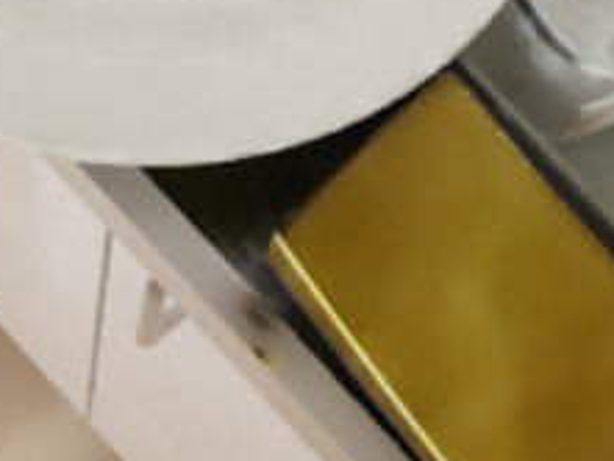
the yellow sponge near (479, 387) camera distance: 48.2 cm
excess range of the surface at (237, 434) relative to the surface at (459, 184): 33.0 cm
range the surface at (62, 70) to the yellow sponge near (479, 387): 14.1 cm
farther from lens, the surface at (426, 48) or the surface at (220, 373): The surface at (220, 373)
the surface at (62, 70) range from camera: 47.4 cm
